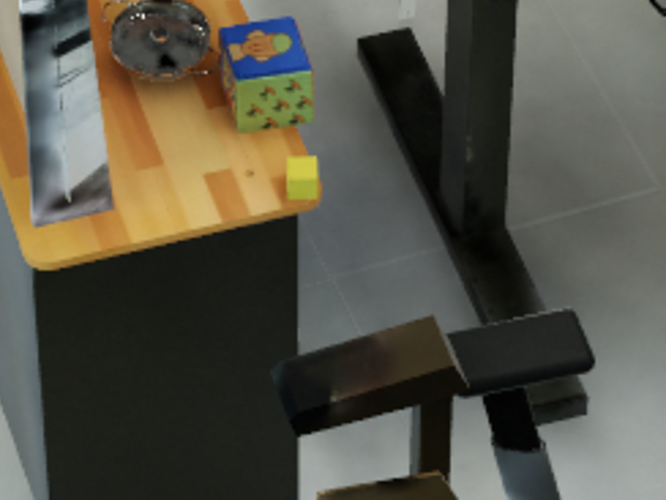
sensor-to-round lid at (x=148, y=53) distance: 13 feet
